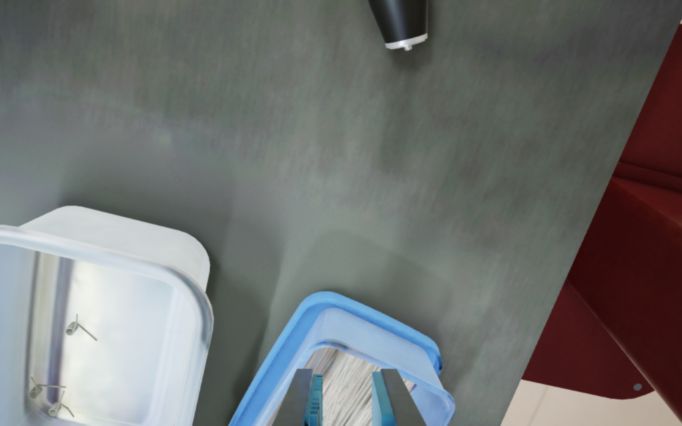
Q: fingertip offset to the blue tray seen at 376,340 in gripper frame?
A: 14 millimetres to the right, then 10 millimetres up, then 60 millimetres forward
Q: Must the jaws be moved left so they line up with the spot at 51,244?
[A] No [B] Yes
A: [B] Yes
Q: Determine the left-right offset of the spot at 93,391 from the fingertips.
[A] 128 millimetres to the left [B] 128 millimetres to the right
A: [A] 128 millimetres to the left
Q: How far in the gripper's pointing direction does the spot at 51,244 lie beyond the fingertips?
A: 8 millimetres
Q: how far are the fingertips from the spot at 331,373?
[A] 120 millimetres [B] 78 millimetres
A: [B] 78 millimetres
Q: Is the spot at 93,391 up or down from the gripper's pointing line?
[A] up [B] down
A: [B] down
